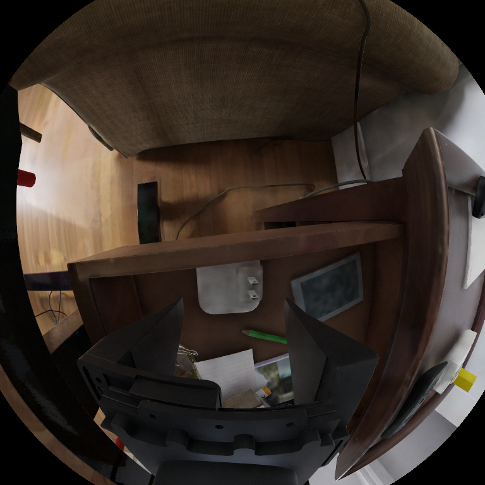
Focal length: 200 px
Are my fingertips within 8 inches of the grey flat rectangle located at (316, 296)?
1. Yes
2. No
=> 1.
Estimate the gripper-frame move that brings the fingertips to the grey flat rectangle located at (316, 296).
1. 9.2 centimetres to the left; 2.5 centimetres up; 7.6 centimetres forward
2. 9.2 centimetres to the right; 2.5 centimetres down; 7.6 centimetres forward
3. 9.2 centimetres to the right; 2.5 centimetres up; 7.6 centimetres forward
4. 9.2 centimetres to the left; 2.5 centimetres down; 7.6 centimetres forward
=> 2.
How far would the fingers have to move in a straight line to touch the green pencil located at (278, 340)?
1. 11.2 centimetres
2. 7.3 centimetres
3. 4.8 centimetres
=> 1.
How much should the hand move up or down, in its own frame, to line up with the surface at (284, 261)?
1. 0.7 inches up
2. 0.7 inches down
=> 1.
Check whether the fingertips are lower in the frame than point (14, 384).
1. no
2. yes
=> 1.
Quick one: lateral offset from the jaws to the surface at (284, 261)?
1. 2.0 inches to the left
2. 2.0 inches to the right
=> 2.
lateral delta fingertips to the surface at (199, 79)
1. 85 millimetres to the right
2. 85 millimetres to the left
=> 2.
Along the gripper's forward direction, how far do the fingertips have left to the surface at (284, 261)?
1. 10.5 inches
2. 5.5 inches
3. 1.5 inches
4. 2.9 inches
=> 4.
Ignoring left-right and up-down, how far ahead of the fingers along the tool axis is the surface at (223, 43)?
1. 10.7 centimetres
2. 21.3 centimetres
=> 1.
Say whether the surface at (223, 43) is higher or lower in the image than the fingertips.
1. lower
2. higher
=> 2.
